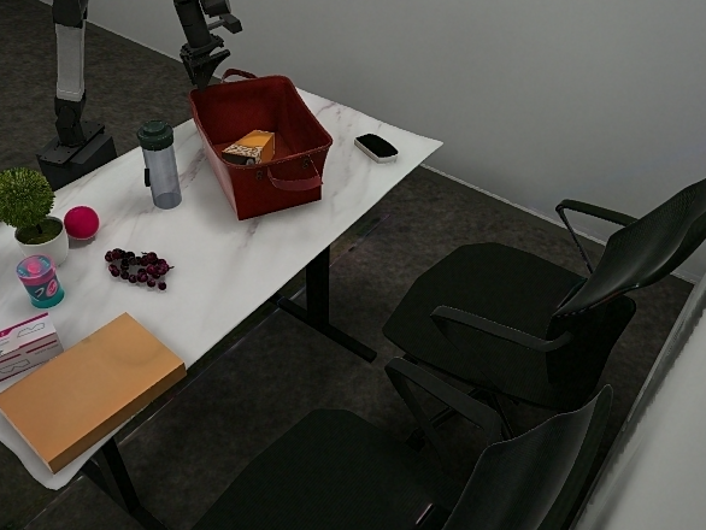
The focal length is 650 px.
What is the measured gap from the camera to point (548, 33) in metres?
2.190

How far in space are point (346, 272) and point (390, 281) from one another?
0.169 m

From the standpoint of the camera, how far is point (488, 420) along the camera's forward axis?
1204 mm

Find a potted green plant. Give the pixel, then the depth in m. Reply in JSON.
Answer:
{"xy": [11, 194], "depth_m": 1.221}

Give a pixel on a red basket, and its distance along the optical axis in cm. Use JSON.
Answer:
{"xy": [309, 148], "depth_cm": 156.8}

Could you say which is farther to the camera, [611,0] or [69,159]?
[611,0]

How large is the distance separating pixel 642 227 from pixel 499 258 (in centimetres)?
45.2

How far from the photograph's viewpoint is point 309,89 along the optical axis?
9.915 ft

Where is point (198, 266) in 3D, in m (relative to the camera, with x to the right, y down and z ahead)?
(-0.333, 0.004, 1.392)

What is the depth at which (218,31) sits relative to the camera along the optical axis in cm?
318.0

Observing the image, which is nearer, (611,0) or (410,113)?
(611,0)

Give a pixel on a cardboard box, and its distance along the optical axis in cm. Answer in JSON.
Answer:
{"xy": [70, 402], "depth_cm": 109.0}

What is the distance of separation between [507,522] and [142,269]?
87.0 cm

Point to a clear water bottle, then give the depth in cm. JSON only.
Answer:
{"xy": [163, 198], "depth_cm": 149.9}

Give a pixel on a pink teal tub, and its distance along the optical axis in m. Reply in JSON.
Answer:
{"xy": [40, 283], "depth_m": 1.244}

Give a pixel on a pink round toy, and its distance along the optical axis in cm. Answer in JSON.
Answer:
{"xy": [86, 224], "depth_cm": 139.8}

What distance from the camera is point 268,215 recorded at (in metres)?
1.525

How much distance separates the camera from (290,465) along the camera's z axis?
138.2cm

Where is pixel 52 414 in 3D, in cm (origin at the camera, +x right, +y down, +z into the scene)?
(-49.9, 24.9, 107.2)

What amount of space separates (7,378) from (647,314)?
6.647 ft

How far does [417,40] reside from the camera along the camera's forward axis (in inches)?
99.07

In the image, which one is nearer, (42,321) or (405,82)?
(42,321)

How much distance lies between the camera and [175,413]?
1.958 m
